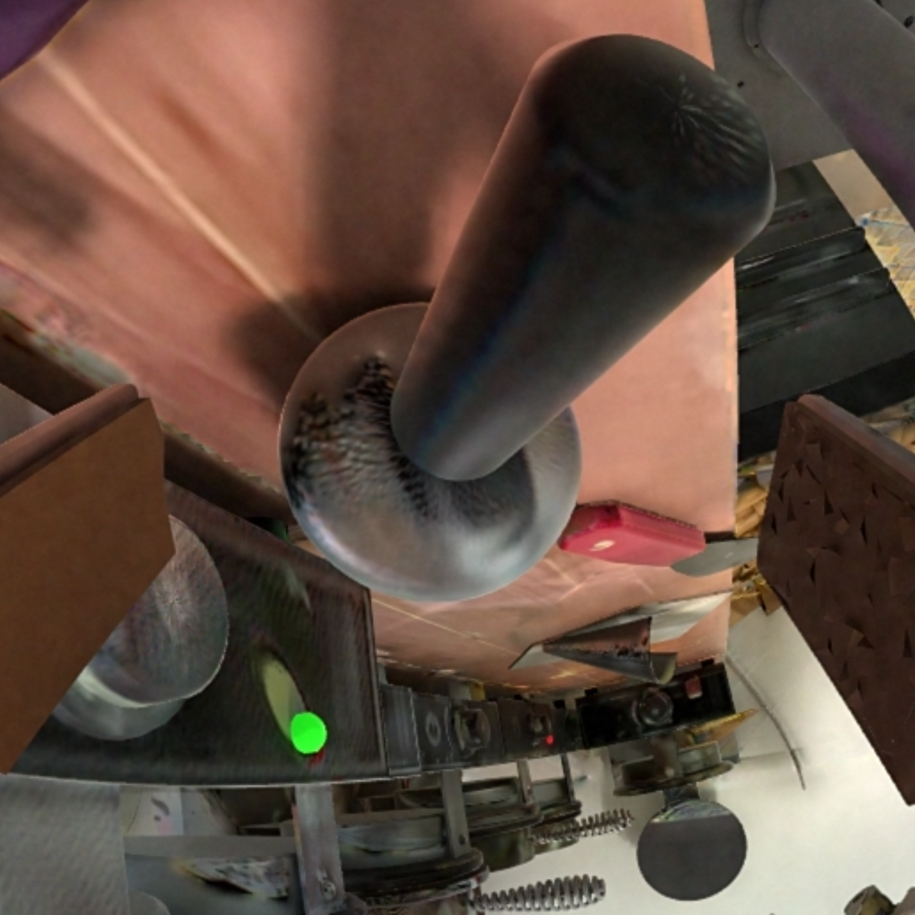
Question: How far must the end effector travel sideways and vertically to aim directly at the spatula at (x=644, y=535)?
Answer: Right by 7.4 cm, down by 10.3 cm

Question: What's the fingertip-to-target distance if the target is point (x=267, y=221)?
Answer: 7.1 cm

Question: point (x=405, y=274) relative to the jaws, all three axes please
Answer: Left by 1.5 cm, up by 2.1 cm, forward by 6.4 cm

